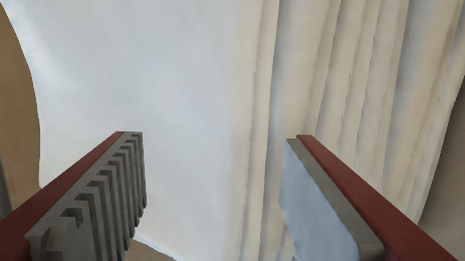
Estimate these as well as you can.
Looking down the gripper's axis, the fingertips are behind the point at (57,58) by 89 mm.
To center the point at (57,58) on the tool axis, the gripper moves 81 mm left and 21 mm up.
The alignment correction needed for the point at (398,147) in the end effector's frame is 75 mm right and 11 mm down.
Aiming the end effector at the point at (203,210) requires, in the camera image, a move down.
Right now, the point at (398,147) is 89 mm from the gripper tips.
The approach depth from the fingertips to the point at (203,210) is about 39 mm.
